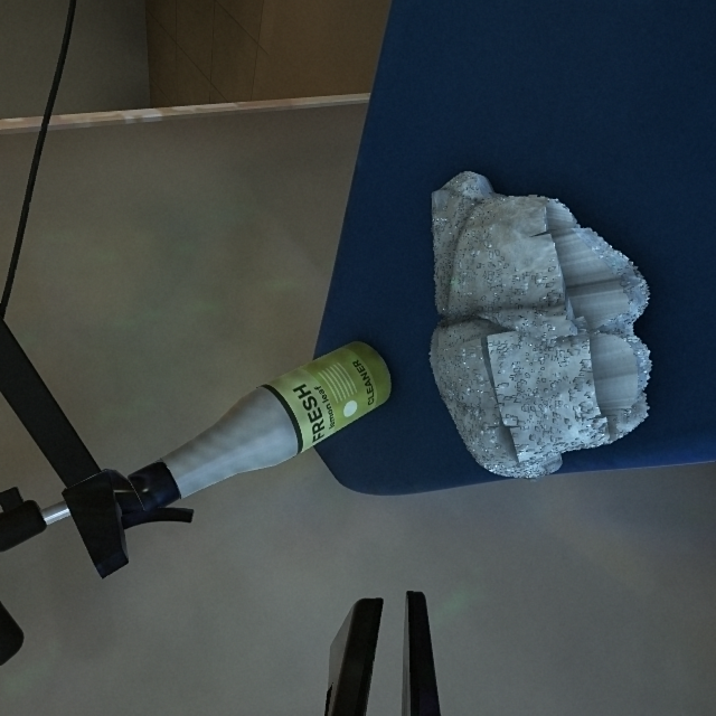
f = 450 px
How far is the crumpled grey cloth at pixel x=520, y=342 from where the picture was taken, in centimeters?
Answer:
21.4 cm.
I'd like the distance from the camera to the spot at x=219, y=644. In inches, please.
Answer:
That's 17.6 in.
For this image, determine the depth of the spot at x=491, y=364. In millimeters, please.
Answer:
Looks like 225 mm.
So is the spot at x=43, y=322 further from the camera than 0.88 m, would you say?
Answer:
no
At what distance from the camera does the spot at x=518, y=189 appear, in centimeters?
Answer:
25.2 cm.
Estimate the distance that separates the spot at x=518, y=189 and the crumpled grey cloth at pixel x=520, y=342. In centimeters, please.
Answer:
It comes to 9.5 cm.
